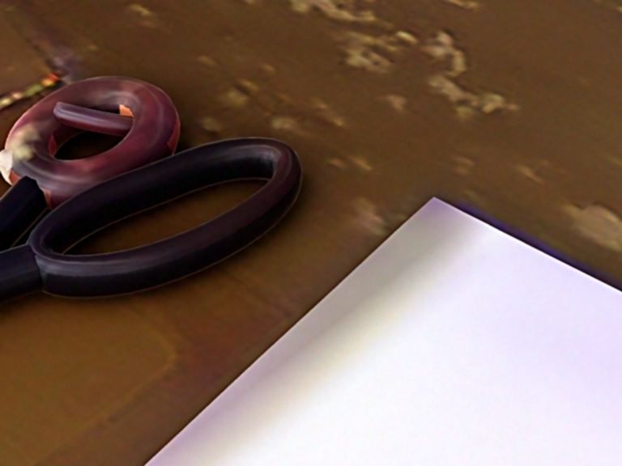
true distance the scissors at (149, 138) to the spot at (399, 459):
0.144 metres.
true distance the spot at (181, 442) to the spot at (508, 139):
0.171 metres.
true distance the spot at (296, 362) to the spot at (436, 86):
0.144 metres.
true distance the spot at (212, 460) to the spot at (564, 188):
0.161 metres.
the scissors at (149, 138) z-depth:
0.507 metres.
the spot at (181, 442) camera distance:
0.431 metres.
